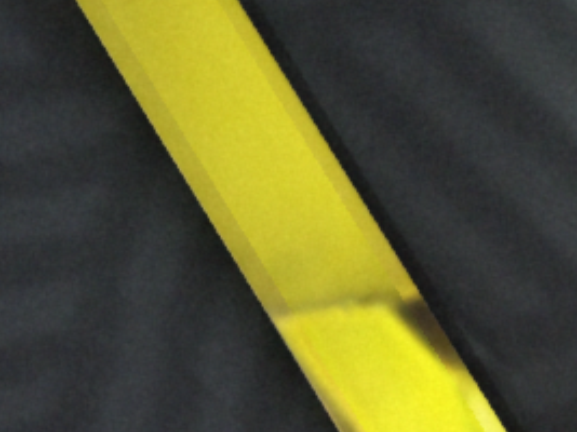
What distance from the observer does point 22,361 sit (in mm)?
451

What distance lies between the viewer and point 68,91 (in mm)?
460

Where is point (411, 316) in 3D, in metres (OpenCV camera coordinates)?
(0.013, 0.011, 0.449)

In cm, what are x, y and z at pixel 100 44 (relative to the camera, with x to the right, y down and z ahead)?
(-2.1, -1.9, 46.2)

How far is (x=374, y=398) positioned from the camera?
44.6 cm

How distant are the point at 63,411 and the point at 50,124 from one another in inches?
1.28

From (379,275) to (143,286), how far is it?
0.026 metres

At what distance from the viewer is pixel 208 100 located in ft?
1.493

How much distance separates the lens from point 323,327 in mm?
448

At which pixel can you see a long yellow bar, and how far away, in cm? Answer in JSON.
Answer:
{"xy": [236, 128], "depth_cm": 45.4}

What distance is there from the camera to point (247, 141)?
454 mm

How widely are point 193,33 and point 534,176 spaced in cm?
4.0

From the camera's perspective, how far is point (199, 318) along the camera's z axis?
1.486 ft

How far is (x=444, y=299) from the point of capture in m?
0.454

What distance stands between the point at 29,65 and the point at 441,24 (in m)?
0.046
